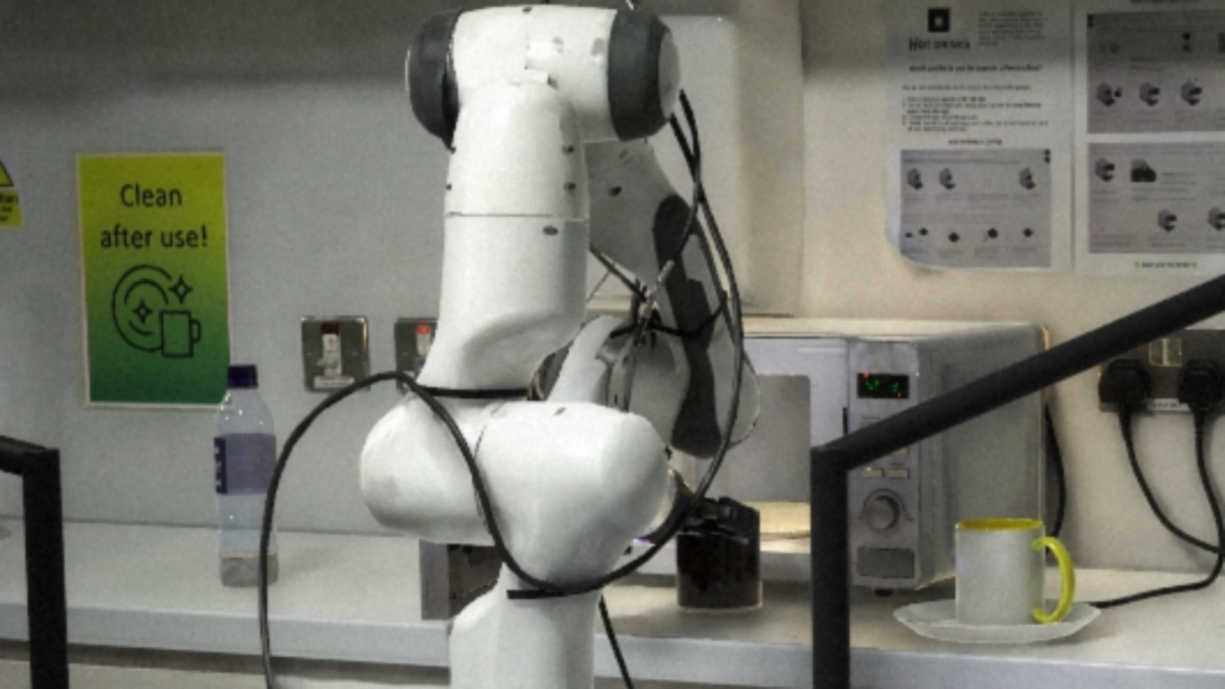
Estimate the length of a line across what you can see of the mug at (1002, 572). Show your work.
True size ≈ 11.0 cm
Edges: (956, 572), (1075, 572)
Size in the image = 1075 - 956 = 119 px
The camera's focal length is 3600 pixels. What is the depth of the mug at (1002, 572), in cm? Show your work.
Distance = focal length × true size / size in the image = 3600 × 11.0 / 119 = 332.8 cm
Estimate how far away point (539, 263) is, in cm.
272.1
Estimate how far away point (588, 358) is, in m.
3.13
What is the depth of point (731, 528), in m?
3.31
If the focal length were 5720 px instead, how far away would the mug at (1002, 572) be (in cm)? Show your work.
Distance = focal length × true size / size in the image = 5720 × 11.0 / 119 = 528.7 cm
